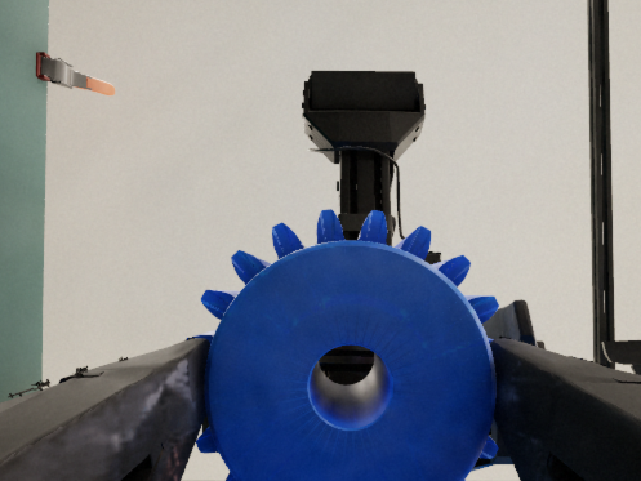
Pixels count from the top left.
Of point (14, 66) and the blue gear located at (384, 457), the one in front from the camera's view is the blue gear located at (384, 457).
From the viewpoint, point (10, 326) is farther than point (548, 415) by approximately 58 centimetres.
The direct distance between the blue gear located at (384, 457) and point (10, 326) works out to 69 centimetres.
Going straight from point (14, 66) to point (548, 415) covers 76 centimetres.
